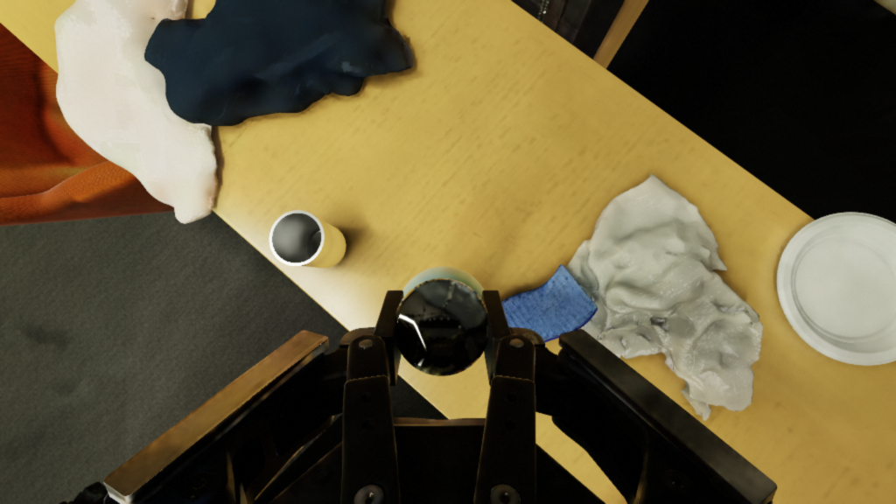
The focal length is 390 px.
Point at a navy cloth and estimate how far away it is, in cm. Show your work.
Location: (226, 50)
Opposite edges: (163, 75), (395, 28)
Span in pixels = √((395 − 163)² + (75 − 28)²) = 237 px
Real span ≈ 28.1 cm
Depth = focal length × real span ÷ span in pixels = 390 × 28.1 ÷ 237 = 46.2 cm
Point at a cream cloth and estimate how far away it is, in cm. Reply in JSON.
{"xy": [120, 76], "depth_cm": 47.5}
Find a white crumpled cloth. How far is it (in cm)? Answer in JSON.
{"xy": [662, 302], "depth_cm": 38.8}
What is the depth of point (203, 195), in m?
0.477
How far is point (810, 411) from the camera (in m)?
0.433
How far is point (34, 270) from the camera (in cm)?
128.3
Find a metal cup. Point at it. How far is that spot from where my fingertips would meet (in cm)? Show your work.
Where the fingertips would meet: pixel (443, 309), depth ≈ 17.4 cm
Metal cup: pixel (302, 236), depth ≈ 46.1 cm
Forward = object depth − fingertip depth = 46.1 − 17.4 = 28.7 cm
Right of the fingertips ≈ -17.2 cm
Down from the fingertips ≈ -4.4 cm
Distance = √(forward² + right² + down²) = √(28.7² + (-17.2)² + (-4.4)²) = 33.7 cm
